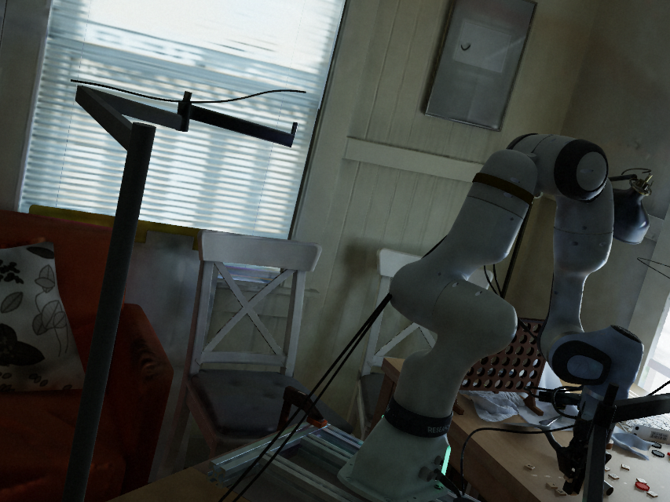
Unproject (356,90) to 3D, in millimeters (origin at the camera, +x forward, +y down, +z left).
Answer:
(2816, -536, -71)

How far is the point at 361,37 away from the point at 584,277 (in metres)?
1.38

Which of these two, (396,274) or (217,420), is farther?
(217,420)

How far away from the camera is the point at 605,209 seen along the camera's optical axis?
156.0 cm

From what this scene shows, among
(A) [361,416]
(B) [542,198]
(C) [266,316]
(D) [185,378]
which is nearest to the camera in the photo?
(D) [185,378]

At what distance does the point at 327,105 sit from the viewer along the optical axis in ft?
9.16

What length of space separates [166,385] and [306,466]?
0.55 meters

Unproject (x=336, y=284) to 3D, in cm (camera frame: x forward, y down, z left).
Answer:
(303.3, 12.0, -0.6)

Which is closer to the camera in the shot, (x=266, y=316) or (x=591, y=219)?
(x=591, y=219)

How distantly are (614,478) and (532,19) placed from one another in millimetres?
1739

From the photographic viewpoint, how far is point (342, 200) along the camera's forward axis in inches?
115.81

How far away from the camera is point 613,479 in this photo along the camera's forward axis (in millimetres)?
1898

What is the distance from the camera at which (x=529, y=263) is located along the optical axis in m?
3.29

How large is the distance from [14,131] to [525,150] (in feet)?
5.14

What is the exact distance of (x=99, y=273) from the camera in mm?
2477

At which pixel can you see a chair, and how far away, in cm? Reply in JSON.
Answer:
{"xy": [243, 245], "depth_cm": 266.3}

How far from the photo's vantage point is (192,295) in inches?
108.75

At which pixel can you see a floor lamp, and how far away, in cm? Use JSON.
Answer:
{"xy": [624, 231], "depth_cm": 247.9}

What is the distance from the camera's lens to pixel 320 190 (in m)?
2.88
